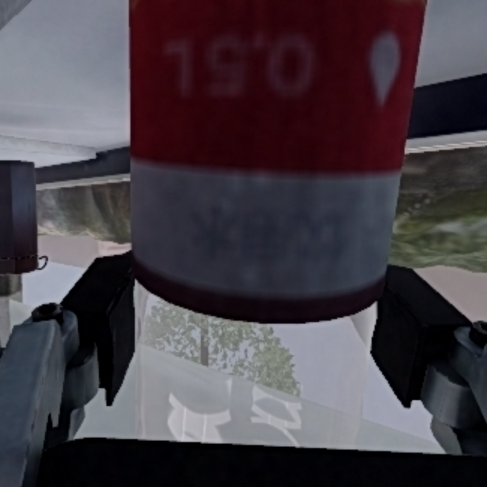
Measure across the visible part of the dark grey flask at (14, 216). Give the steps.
Actual span ≈ 17.0 cm
Edges: (12, 160), (16, 257)
Span in the image = √((16 - 12)² + (257 - 160)²) = 97 px
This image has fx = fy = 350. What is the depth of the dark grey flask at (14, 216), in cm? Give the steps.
Depth = focal length · actual span / span in the image = 350 · 17.0 / 97 = 61.3 cm
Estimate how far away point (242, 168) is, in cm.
5.6
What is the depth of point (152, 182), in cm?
6.6
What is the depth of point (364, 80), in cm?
5.5
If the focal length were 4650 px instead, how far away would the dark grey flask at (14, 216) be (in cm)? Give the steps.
Depth = focal length · actual span / span in the image = 4650 · 17.0 / 97 = 814.9 cm
